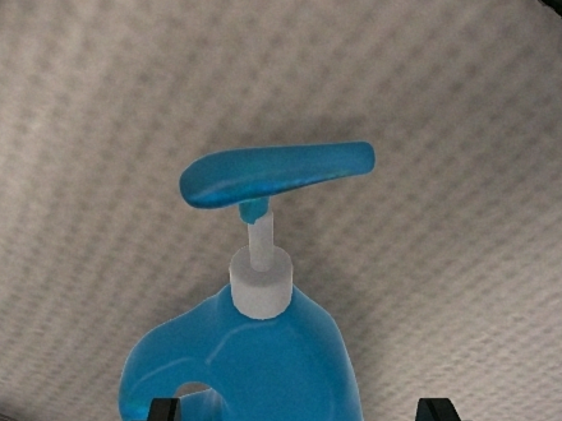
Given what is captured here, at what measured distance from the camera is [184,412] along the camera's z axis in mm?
288

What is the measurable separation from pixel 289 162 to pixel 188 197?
0.04 m

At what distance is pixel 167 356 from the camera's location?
22.0cm

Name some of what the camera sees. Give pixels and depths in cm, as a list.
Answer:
- blue detergent bottle (271, 357): 21.4 cm

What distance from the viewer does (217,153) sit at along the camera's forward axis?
0.538 ft

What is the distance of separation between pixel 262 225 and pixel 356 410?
12.2 centimetres

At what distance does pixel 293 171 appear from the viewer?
0.16 meters

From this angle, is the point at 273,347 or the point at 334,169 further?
the point at 273,347

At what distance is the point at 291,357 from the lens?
213 mm

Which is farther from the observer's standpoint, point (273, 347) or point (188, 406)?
point (188, 406)

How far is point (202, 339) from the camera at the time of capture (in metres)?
0.21

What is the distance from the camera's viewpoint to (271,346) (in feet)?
0.69

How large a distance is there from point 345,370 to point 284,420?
3.6 centimetres

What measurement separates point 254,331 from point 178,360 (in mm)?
42

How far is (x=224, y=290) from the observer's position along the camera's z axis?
0.22 metres

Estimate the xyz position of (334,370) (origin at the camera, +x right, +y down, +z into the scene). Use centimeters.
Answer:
(2.3, 7.2, 22.2)

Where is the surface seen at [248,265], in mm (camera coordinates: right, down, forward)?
(-14, 23, 197)

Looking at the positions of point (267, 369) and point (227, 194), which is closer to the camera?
point (227, 194)
